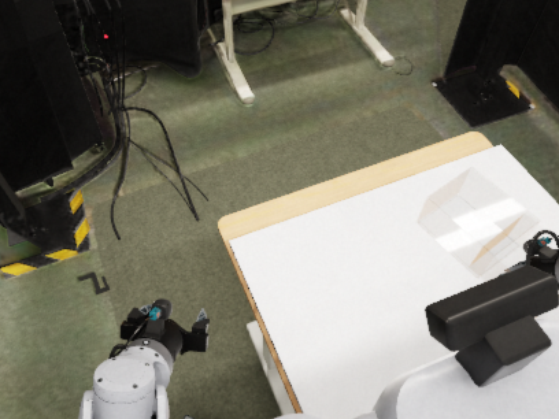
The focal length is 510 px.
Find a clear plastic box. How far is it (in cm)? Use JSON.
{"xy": [470, 218], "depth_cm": 113.5}
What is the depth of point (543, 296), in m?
0.42
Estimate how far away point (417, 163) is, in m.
1.40
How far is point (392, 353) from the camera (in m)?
1.07
